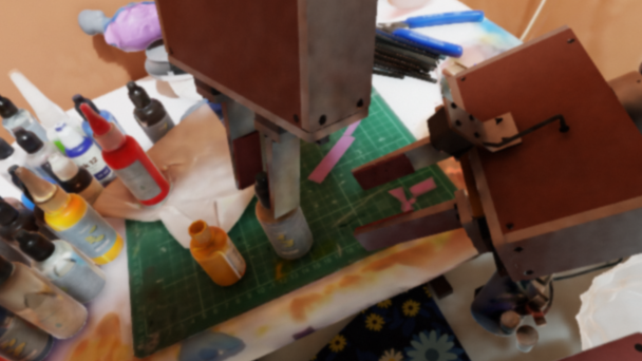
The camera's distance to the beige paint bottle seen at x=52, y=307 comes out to 34.5 cm.
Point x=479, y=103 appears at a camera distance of 30.1 cm.
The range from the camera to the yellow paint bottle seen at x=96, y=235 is 39.4 cm.
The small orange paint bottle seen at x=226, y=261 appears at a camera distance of 34.4 cm.
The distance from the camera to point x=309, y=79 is 20.2 cm.
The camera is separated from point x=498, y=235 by 23.6 cm.
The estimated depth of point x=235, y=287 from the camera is 36.3 cm.
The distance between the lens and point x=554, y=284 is 101.8 cm.
